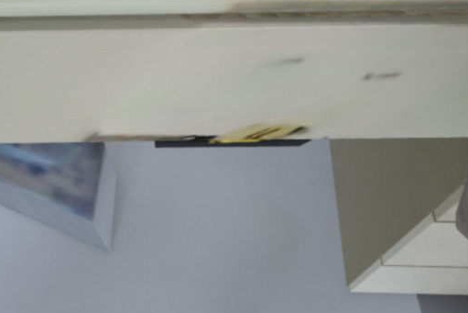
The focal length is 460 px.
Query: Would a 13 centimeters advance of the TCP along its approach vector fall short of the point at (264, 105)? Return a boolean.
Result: true
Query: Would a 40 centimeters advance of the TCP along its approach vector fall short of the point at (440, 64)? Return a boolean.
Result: false
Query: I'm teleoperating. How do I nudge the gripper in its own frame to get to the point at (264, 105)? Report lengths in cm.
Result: 5.4 centimeters to the right, then 6.4 centimeters down, then 27.4 centimeters forward
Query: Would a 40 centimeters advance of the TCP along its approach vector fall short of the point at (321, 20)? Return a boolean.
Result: false
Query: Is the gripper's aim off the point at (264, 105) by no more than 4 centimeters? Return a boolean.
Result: false
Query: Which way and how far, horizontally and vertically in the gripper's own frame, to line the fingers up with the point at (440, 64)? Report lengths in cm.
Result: 16.5 centimeters to the right, then 2.9 centimeters down
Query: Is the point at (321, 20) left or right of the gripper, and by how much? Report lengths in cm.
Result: 7.8 centimeters to the right
